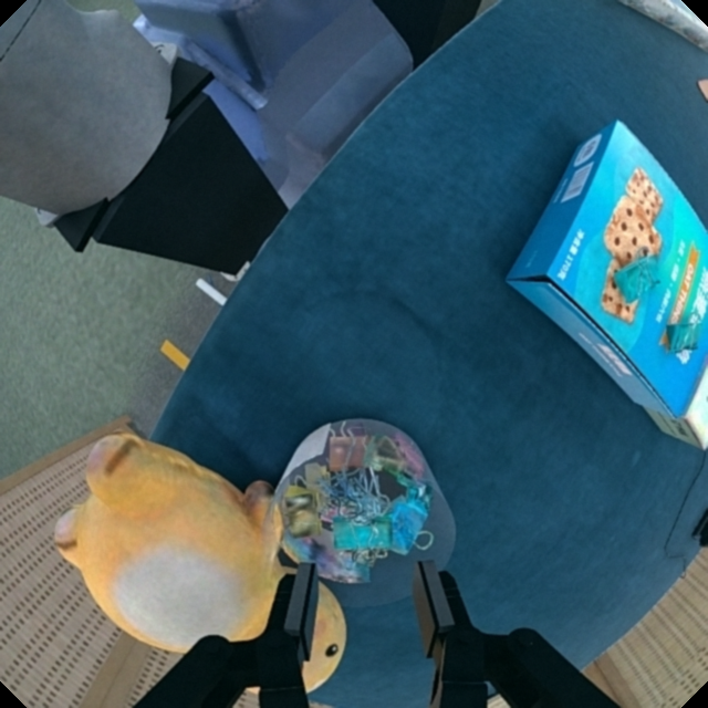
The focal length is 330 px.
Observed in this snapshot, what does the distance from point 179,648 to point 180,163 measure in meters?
0.333

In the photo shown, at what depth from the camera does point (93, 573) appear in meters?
0.105

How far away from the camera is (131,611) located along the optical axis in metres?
0.101

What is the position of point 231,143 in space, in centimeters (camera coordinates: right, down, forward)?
(-11.2, -19.4, 24.9)

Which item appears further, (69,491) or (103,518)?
(69,491)

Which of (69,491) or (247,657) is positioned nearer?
(247,657)

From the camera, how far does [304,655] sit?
8.0 centimetres

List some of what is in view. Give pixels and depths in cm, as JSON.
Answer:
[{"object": "teal binder clip", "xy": [345, 532], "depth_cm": 16.2}]

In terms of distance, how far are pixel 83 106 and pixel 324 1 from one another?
275 millimetres

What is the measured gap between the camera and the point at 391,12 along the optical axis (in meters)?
0.327

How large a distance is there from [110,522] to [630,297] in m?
0.294

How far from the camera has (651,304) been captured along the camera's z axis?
0.143 metres

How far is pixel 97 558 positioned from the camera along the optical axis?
0.107 metres

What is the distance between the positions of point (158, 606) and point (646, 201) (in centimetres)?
34.7

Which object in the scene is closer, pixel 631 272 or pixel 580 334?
pixel 631 272

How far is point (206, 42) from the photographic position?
0.693 feet

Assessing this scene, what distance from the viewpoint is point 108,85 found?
0.114 meters

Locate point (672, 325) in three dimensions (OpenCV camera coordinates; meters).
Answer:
(0.198, -0.018, 0.139)
